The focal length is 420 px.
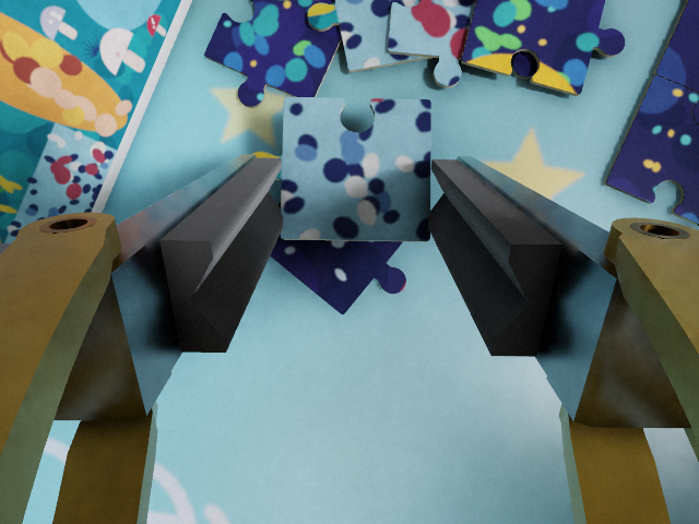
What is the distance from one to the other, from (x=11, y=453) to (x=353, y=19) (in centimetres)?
16.9

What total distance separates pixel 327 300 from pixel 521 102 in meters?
0.105

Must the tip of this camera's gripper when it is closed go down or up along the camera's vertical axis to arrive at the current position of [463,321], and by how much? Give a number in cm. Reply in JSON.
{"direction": "down", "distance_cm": 4.4}

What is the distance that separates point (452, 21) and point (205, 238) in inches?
5.46

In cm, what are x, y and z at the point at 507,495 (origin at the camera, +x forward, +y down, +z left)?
(15.7, 8.8, -5.9)

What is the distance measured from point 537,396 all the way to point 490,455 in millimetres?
28

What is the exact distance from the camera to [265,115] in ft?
0.530

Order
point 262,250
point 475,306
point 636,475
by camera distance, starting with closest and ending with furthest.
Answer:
point 636,475
point 475,306
point 262,250

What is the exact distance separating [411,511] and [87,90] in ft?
0.625

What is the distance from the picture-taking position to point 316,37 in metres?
0.159

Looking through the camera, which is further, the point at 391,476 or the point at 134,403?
the point at 391,476

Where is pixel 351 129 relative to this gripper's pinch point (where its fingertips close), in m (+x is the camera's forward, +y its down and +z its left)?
(0.032, -0.029, 0.001)

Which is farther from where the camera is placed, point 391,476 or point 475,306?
point 391,476

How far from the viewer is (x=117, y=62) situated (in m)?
0.147

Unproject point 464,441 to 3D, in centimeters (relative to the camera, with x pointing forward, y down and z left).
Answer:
(15.8, 6.8, -4.3)

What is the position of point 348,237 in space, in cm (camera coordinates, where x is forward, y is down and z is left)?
(12.7, -0.7, 0.0)

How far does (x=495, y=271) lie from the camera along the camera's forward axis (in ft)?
0.258

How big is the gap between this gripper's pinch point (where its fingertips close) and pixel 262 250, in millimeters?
41

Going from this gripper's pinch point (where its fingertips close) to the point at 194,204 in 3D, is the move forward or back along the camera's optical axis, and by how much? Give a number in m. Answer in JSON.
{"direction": "back", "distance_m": 0.052}

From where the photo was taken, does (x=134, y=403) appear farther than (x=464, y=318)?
No

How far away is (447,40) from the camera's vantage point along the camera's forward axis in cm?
15.4

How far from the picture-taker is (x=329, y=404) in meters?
0.160

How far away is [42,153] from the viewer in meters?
0.138

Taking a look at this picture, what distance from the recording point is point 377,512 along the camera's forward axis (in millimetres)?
159

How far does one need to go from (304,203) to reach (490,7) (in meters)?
0.102

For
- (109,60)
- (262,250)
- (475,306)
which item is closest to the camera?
(475,306)

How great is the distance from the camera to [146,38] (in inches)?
6.01
